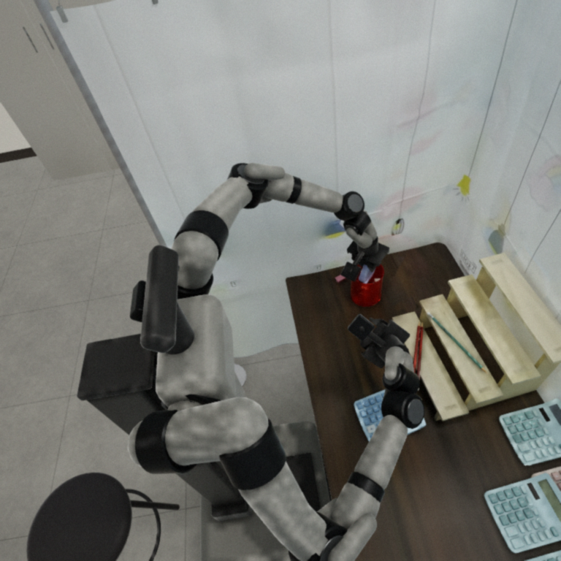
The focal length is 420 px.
If you stretched a string from the light teal calculator @ <527, 513> straight to the light wooden tiered shelf @ <534, 313>, how long would it be? Measure in inches. A rough figure will do. Write numbers in words. seventeen inches
Give an estimate of the distance between pixel <213, 549> and pixel <555, 356>. Measure in inches. A rough figure will do. Write numbers in words. forty-nine inches
Depth reading at the light teal calculator @ <527, 513>? Measure in inches. A rough figure will do. Write numbers in words. thirty-seven inches
What's the camera's distance to the light wooden tiered shelf @ <534, 313>? Measure in inches. A rough figure will do. Write numbers in words. thirty-nine inches
